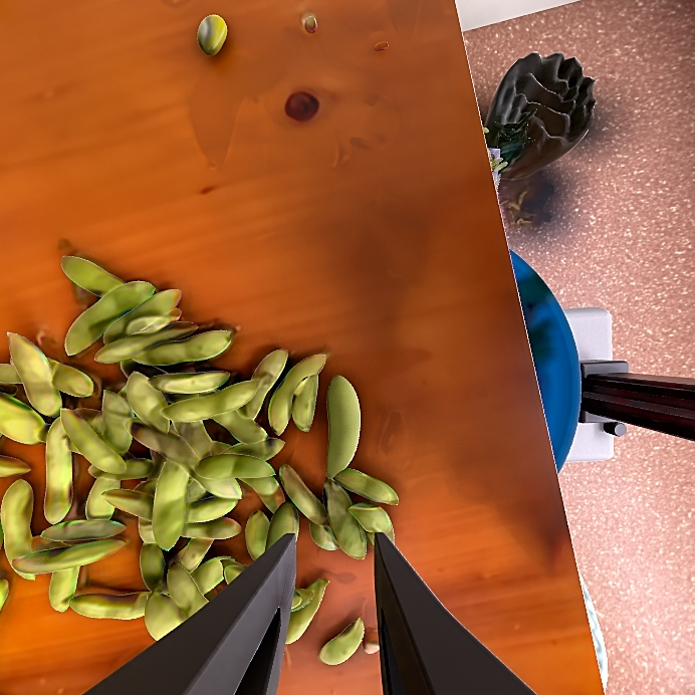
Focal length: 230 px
Of the pair the green pod @ 345,418 and the spot at 632,321, the one farther out is the spot at 632,321.
Relative to the camera, the spot at 379,366 sits at a depth of eleven centimetres.
The camera's distance to the spot at 592,402 comes out to fifty-seven centimetres.
Judging by eye, the spot at 200,489 is eleven centimetres from the camera.
